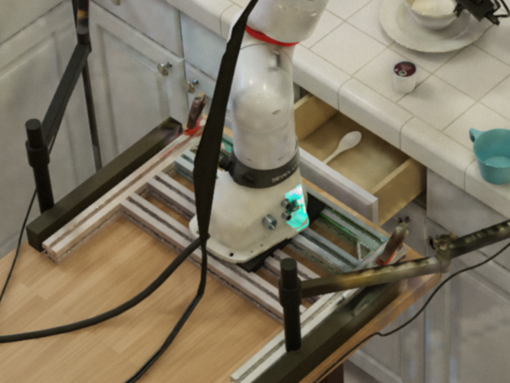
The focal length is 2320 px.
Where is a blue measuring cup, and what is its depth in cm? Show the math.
Pixel: (501, 169)
Edge pixels: (495, 128), (509, 182)
Size in the image = √((509 − 495)² + (182 − 128)²) = 56 px
True size ≈ 10.1 cm
Depth = focal length × true size ÷ size in the image = 2320 × 10.1 ÷ 56 = 418.4 cm
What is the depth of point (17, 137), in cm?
500.8
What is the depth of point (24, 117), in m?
4.99
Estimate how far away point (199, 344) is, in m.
4.03
